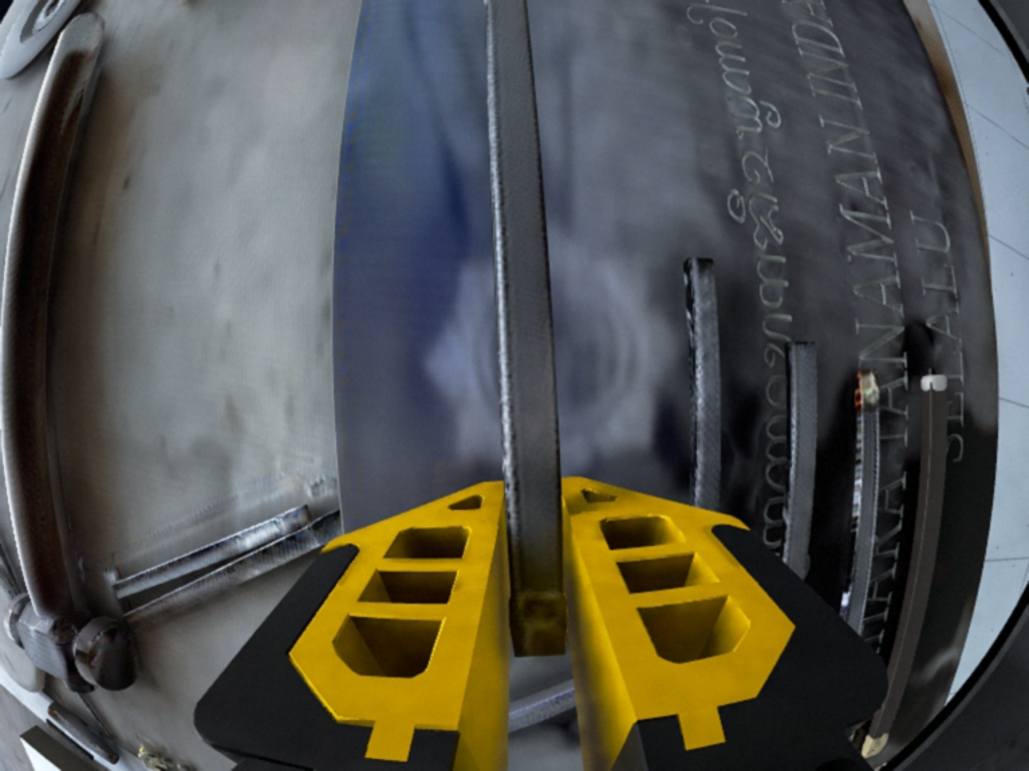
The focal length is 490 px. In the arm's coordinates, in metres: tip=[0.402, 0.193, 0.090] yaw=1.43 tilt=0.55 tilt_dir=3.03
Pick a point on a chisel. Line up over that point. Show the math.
Chisel: at (868, 437)
Going straight down, the gripper lands at: (532, 488)
Gap right in the image ≈ 0.087 m
Gap up in the image ≈ 0.005 m
Image right, in the arm's axes = (cos(yaw), sin(yaw)) = (cos(1.43), sin(1.43)) = (0.140, 0.990)
Image up, in the arm's axes = (-sin(yaw), cos(yaw)) = (-0.990, 0.140)
Move = gap right × image right + gap up × image up = 0.087 × (0.140, 0.990) + 0.005 × (-0.990, 0.140) = (0.007, 0.087) m
New position = tip + move = (0.402, 0.193) + (0.007, 0.087) = (0.409, 0.280) m
Distance to move = √(0.007² + 0.087²) = 0.087 m
Lined up before moving (within 0.02 m)? 0.087 ≥ 0.02, so no
